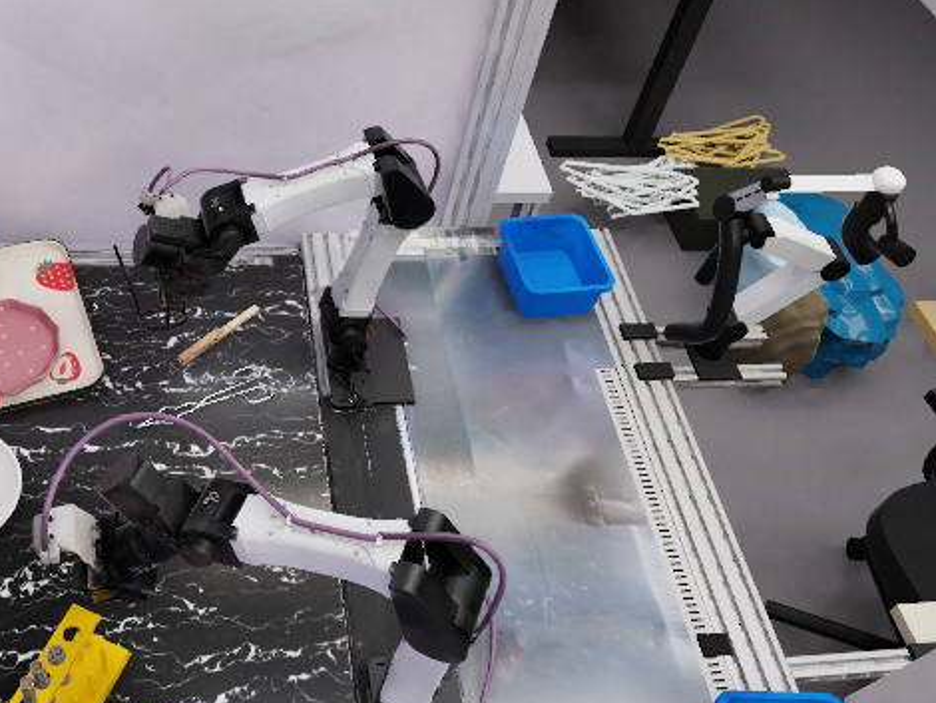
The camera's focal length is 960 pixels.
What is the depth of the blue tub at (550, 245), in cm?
170.6
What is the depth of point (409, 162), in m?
1.32
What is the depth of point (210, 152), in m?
1.67
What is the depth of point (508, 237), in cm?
172.9
